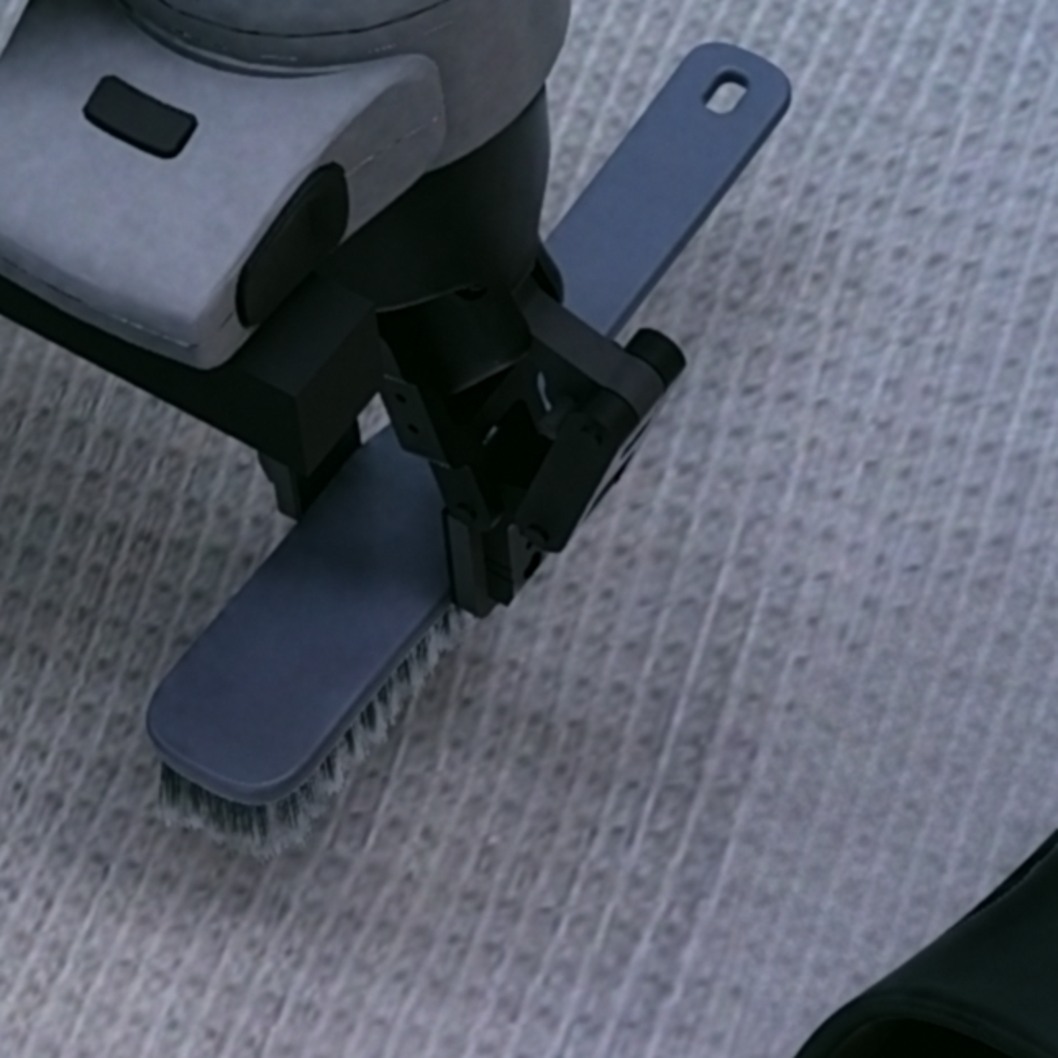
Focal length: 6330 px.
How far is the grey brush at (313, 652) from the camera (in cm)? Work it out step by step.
Actual size ≈ 4.3 cm
Edges: (237, 591), (393, 717)
Apparent size = √((393 - 237)² + (717 - 591)²) = 201 px
Depth = focal length × actual size / apparent size = 6330 × 4.3 / 201 = 135.4 cm
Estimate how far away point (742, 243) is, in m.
1.434
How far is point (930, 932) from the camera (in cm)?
133.1
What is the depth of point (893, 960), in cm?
132.9
